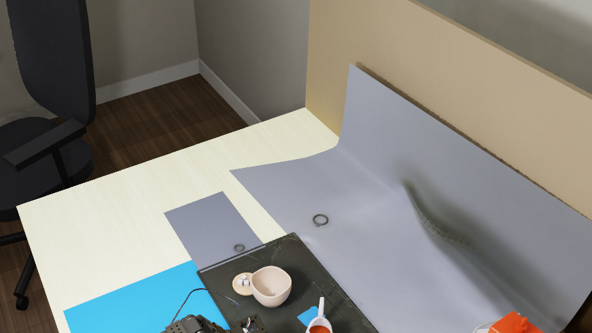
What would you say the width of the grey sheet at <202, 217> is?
0.17 metres

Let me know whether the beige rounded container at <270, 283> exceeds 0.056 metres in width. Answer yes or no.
yes

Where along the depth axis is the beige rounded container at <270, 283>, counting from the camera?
1.22 metres

